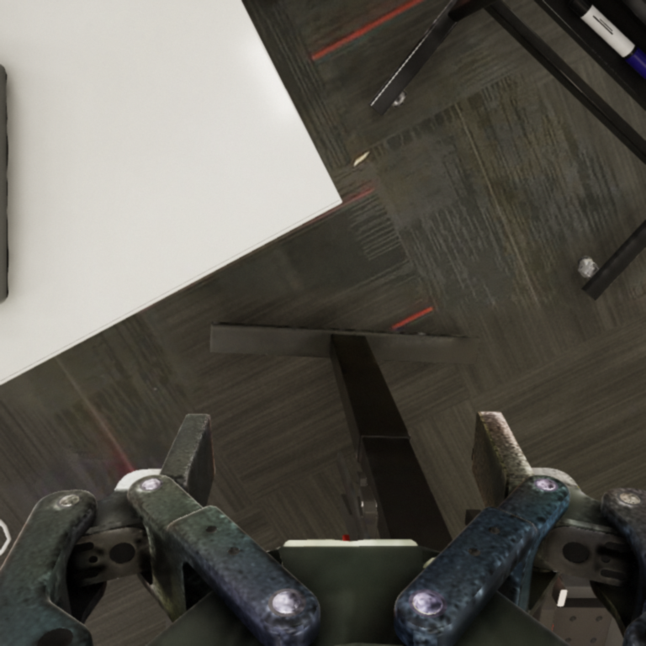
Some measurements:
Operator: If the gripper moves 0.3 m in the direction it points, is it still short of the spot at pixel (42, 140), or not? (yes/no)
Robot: No.
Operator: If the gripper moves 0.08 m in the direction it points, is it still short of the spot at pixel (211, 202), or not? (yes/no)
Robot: Yes.
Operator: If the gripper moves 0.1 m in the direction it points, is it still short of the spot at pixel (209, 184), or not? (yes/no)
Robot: Yes.
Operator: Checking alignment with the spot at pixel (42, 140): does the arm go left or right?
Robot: Left.
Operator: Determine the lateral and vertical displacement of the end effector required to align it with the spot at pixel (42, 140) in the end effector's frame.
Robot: 0.148 m to the left, 0.088 m up.
